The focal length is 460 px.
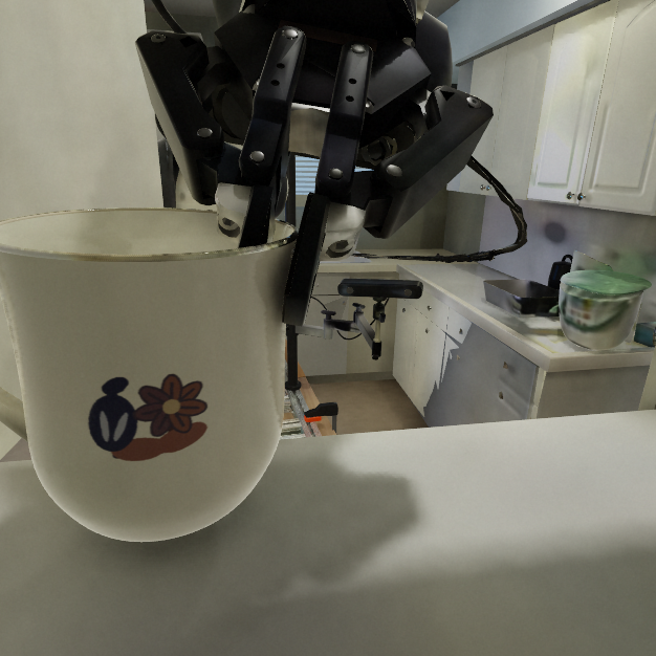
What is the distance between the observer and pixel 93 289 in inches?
4.12

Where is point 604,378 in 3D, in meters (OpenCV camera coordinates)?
(1.031, 0.190, 1.706)

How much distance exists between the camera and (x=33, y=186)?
266 mm

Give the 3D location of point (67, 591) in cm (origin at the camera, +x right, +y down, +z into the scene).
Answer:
(-8.1, 8.2, 14.3)

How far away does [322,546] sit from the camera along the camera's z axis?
16.2cm

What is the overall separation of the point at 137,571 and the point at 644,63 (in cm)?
197.8

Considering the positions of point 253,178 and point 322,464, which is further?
point 322,464

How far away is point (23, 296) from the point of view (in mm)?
110

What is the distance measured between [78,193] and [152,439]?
0.886 ft

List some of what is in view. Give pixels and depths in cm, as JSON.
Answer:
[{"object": "white mug", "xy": [130, 311], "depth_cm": 10.8}, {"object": "container", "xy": [588, 318], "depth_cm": 158.8}]

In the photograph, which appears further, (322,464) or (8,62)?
(8,62)

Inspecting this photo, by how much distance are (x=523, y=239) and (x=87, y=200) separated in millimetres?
329

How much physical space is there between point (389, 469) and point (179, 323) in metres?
0.13

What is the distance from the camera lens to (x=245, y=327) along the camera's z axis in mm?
126

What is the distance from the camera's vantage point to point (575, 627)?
0.13m

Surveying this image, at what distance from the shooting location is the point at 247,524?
172 mm

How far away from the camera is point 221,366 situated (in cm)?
12.4

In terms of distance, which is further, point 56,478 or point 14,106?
point 14,106
